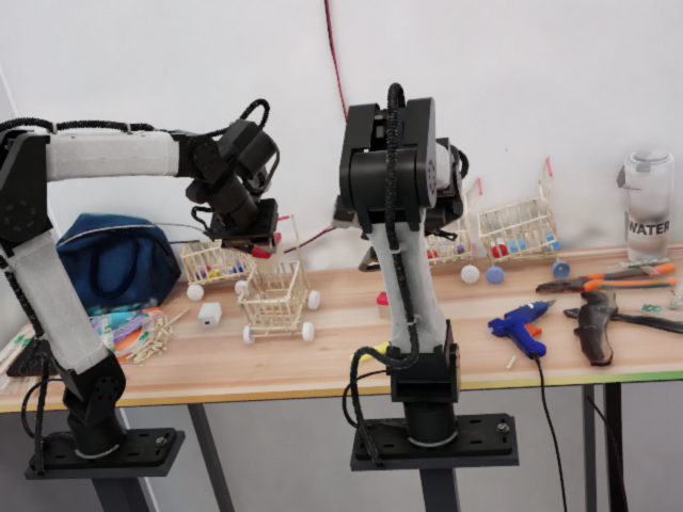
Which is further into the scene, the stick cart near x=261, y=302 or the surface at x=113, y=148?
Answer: The stick cart near x=261, y=302 is further away.
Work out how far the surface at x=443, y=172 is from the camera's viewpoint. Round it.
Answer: Depth: 97 cm.
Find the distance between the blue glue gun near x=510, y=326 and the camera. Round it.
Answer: Somewhere near 116 cm.
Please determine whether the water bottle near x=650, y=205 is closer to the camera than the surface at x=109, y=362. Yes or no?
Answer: no
